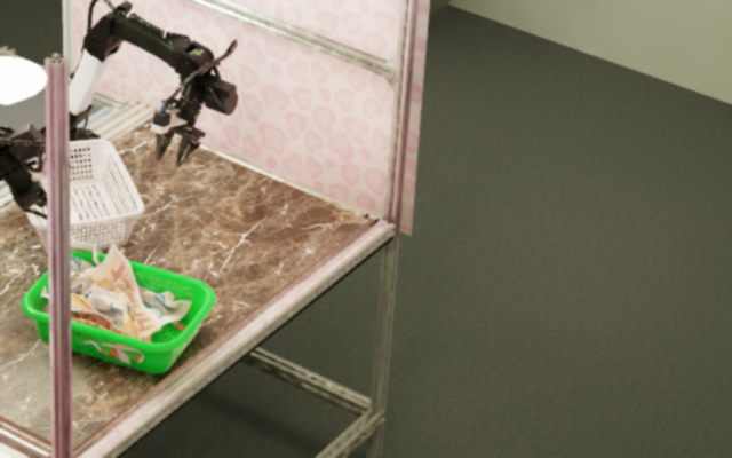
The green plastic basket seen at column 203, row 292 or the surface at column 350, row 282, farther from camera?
surface at column 350, row 282

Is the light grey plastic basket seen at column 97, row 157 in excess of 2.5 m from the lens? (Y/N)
Y

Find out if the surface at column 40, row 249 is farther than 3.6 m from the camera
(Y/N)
Y

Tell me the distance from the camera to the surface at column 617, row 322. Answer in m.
5.94

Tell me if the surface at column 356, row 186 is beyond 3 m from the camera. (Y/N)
Y

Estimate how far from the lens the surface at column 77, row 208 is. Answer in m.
4.89

